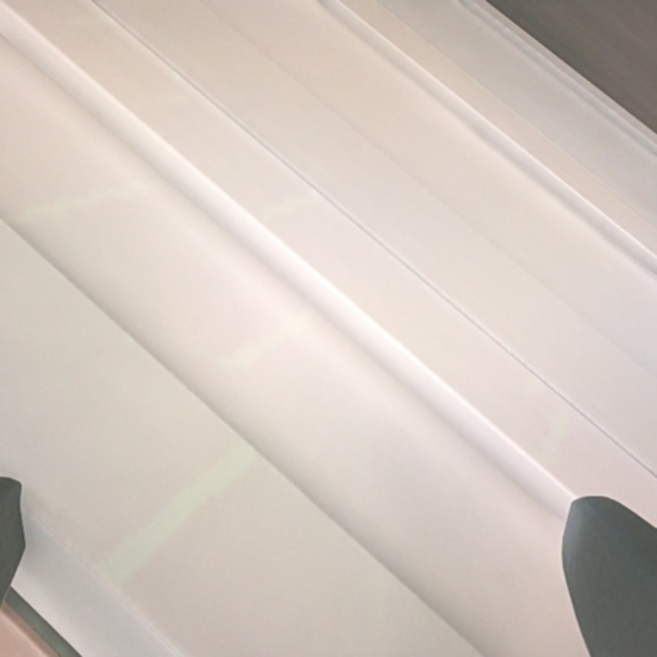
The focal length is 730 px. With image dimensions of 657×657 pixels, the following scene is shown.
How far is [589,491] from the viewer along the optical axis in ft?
0.613

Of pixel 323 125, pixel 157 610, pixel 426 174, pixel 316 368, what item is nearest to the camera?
pixel 157 610

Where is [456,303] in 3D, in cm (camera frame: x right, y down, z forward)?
(3.9, -0.8, 22.3)

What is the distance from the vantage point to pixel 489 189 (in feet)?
1.133

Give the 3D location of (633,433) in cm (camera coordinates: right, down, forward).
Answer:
(9.4, 3.2, 22.5)

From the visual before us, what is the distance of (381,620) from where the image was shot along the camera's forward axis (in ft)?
0.403

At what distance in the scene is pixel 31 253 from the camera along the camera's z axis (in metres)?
0.140

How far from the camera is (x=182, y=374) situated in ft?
0.493

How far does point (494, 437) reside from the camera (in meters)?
0.185

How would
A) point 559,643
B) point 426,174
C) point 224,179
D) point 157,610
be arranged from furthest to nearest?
1. point 426,174
2. point 224,179
3. point 559,643
4. point 157,610

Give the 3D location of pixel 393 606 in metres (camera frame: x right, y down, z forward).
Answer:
(0.011, 0.048, 0.126)

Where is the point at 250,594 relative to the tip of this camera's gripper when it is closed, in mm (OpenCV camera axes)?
(-7, 11, 11)

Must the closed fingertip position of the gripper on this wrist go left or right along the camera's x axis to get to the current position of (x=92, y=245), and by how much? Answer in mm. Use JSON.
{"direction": "left", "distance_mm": 48}

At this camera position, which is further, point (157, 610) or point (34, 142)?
point (34, 142)

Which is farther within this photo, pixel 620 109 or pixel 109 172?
pixel 620 109

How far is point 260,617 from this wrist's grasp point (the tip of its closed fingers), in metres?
0.017

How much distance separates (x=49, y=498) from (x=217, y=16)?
235 mm

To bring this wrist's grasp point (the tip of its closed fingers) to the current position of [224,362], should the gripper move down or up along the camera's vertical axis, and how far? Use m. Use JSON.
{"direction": "up", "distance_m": 0.023}

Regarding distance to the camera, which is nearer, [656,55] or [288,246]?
[288,246]

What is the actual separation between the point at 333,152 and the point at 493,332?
0.086 meters

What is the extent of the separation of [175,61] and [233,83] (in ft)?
0.071

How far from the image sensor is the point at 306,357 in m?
0.177

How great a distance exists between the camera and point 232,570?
11.4cm

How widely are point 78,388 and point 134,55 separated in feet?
0.459

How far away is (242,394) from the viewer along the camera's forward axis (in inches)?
6.12

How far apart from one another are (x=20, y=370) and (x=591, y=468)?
146 mm
